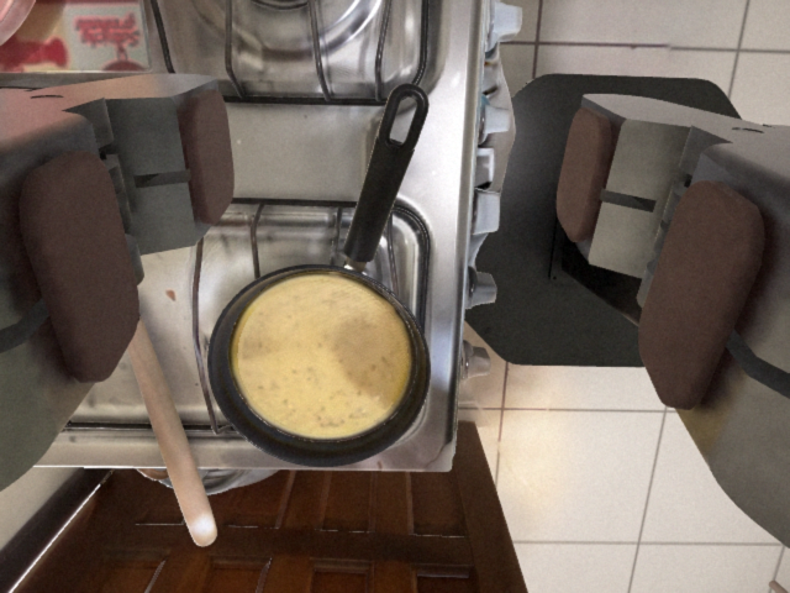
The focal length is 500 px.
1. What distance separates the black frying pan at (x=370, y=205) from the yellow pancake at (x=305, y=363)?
approximately 4.9 inches
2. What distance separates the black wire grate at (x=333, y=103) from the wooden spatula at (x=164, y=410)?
approximately 9.9 inches
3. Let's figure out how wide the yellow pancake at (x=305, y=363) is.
approximately 4.8 inches
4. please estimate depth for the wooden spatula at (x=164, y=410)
approximately 14.4 inches
